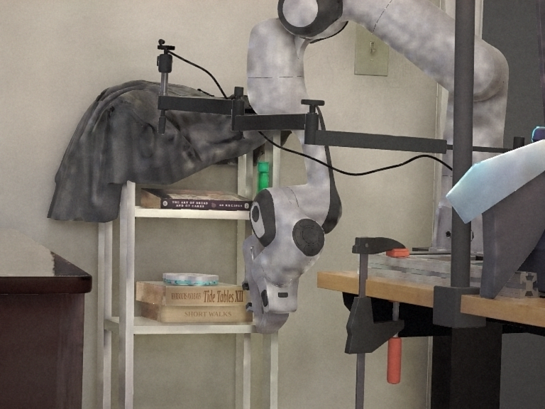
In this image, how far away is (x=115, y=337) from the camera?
10.318 ft

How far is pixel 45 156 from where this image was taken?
3080 millimetres

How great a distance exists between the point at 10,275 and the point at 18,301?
0.04m

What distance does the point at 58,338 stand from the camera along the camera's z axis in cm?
215.8

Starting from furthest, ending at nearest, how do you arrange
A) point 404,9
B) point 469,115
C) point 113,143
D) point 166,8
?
point 166,8 → point 113,143 → point 404,9 → point 469,115

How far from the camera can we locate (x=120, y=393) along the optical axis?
2.93 meters

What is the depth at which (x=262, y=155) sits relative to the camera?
10.558 ft

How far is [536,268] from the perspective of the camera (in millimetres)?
2274

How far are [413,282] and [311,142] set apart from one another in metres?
0.32

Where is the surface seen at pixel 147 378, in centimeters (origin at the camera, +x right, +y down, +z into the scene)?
(-26.6, 37.1, 317.1)

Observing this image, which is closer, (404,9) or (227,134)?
(404,9)

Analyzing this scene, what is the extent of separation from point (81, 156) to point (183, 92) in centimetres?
24.1

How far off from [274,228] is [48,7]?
2.295 ft

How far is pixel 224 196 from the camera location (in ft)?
10.06

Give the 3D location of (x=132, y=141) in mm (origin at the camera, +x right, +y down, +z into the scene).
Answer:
(-271, -122, 2873)

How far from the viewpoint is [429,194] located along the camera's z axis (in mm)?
3339

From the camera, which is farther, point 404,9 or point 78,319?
point 404,9
